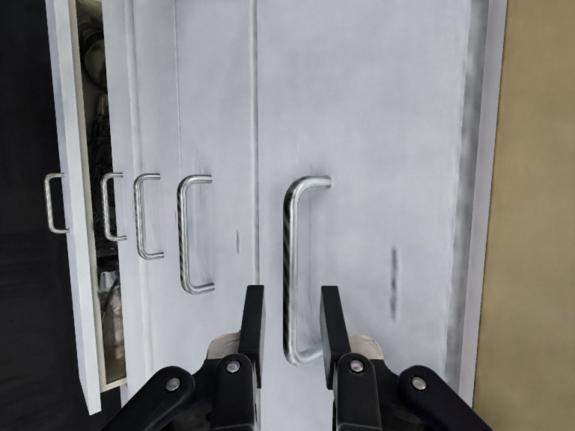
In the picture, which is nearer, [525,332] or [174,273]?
[525,332]

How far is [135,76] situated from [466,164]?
17.63 inches

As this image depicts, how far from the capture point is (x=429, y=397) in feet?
0.31

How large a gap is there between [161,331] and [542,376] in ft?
1.44

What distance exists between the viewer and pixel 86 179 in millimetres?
538

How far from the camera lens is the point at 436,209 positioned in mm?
133

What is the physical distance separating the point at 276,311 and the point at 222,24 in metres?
0.23

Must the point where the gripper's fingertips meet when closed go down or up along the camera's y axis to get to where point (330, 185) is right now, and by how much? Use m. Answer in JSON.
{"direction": "up", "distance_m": 0.056}

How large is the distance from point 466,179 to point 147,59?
403mm

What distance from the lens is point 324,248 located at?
0.603 ft

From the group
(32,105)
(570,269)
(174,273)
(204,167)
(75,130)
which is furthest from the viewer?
(32,105)

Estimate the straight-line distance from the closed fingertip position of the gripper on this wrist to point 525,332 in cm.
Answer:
8.9

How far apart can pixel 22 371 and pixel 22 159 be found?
0.47m

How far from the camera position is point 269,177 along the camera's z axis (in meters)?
0.22

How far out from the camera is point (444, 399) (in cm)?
9.2

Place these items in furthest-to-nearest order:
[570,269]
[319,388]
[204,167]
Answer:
[204,167] → [319,388] → [570,269]

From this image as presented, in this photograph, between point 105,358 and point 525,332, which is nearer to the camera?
point 525,332

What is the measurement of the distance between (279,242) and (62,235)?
0.72 metres

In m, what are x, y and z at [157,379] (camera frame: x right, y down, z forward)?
(-0.040, 0.051, 0.098)

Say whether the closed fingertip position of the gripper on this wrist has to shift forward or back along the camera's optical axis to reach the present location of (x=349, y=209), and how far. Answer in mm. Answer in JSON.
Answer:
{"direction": "forward", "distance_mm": 20}

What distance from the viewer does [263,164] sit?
0.727ft

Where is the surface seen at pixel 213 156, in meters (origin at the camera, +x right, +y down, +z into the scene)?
(-0.066, -0.052, 0.277)

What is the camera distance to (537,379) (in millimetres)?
106

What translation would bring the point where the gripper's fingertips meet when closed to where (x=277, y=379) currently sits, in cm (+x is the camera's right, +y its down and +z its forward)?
(-1.0, 8.1, 8.3)

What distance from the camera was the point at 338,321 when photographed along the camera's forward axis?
12.3cm

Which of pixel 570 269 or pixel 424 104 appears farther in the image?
pixel 424 104

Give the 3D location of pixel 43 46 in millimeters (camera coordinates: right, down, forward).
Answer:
(-520, -361, 668)
